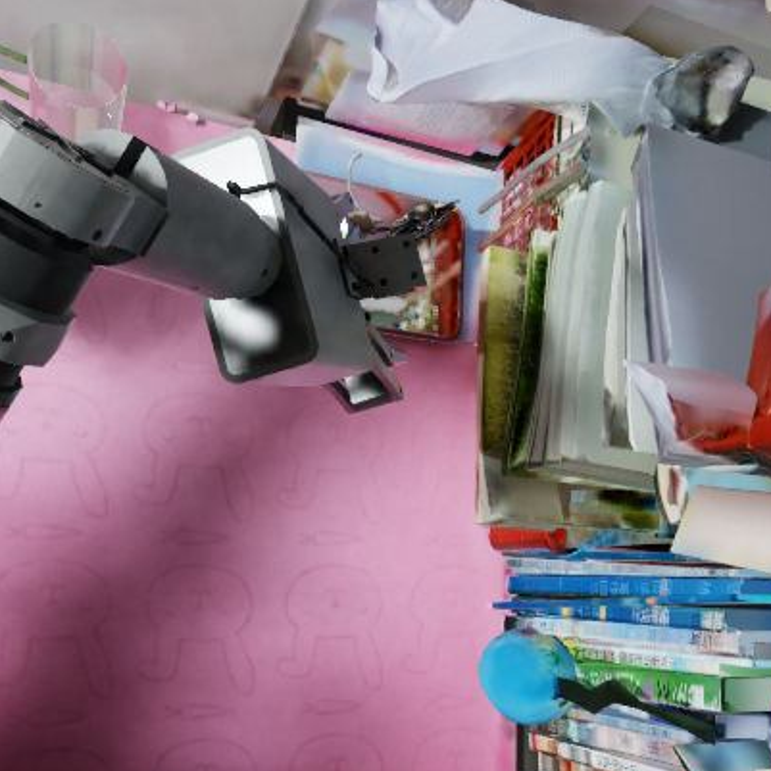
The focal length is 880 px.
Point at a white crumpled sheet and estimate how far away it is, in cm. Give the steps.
Pixel: (489, 50)
Edge pixels: (377, 13), (636, 129)
Span in the image = sqrt((636 - 377)^2 + (129 - 13)^2) = 284 px
Real span: about 19.6 cm
Depth = focal length * real span / span in the image = 880 * 19.6 / 284 = 60.7 cm
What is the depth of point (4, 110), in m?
0.220
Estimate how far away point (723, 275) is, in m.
0.561
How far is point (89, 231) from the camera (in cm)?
22.7
